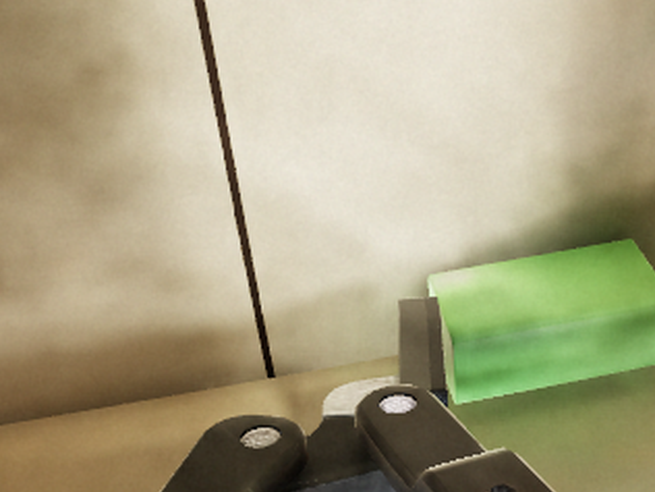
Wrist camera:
**Question:** Is pixel (x=403, y=231) farther from the camera than pixel (x=117, y=59)?
**Answer:** yes

**Question:** the green toy bar at (x=523, y=320) further from lens than pixel (x=181, y=468)
**Answer:** yes

**Question:** How far off is the green toy bar at (x=523, y=320) from pixel (x=181, y=468)? Use a full sentence.
**Answer:** Measured in 3D, the distance from pixel (x=181, y=468) to the green toy bar at (x=523, y=320) is 76 mm.

**Question:** Can you tell me whether pixel (x=262, y=432) or pixel (x=79, y=113) is closer to the camera? Use a full sentence.
**Answer:** Out of pixel (x=262, y=432) and pixel (x=79, y=113), closest to the camera is pixel (x=262, y=432).

**Question:** Looking at this photo, what's the depth of pixel (x=483, y=158)? Use a full sentence.
**Answer:** As far as I can tell, pixel (x=483, y=158) is 167 mm from the camera.

**Question:** For this image, determine the depth of pixel (x=133, y=434). Tell me briefly.
**Answer:** The depth of pixel (x=133, y=434) is 179 mm.

